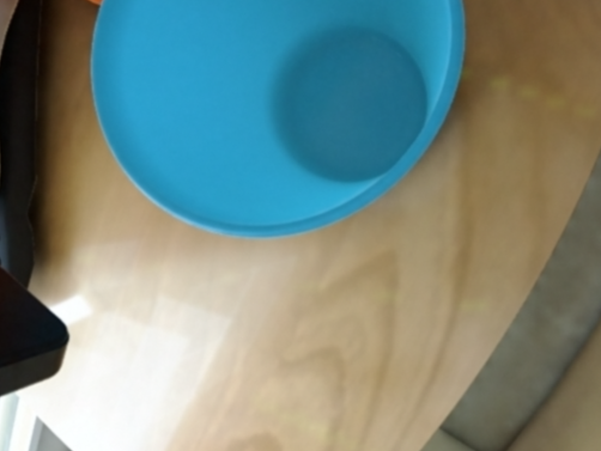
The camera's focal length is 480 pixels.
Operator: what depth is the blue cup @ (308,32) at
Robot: 0.154 metres.
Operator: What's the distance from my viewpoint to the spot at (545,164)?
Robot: 0.143 metres.
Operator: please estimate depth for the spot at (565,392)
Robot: 0.309 metres.
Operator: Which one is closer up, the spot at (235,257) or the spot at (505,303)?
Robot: The spot at (505,303).
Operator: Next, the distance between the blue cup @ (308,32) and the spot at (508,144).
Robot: 0.076 metres.
